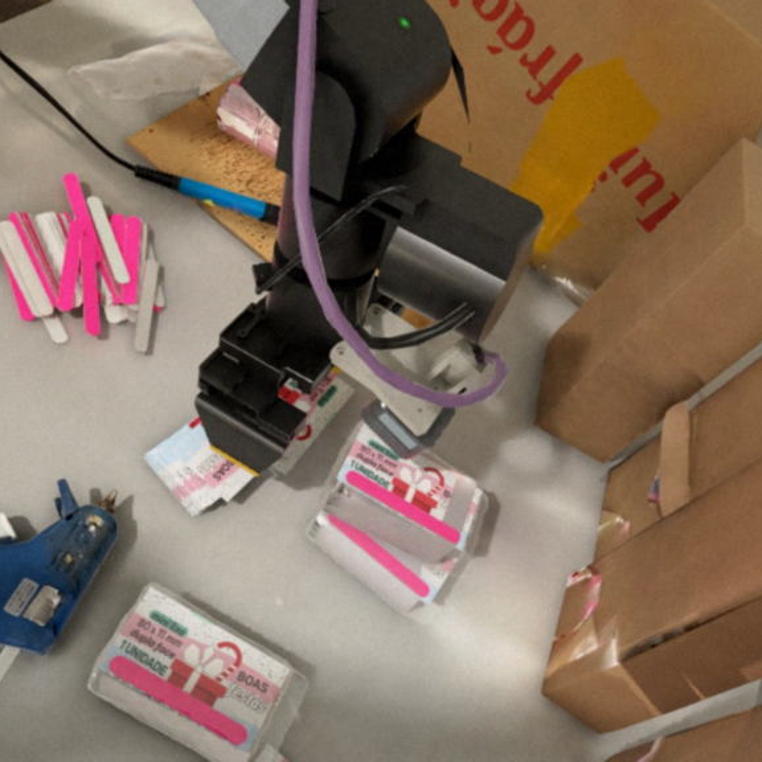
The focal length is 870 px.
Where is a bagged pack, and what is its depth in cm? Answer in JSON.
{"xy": [402, 496], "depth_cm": 53.1}
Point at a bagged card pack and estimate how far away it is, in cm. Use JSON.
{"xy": [213, 670], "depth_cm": 46.0}
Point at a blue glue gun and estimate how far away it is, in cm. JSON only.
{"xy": [15, 598], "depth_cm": 45.3}
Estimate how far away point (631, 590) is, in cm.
53.6
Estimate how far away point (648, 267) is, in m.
0.616
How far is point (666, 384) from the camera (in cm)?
62.1
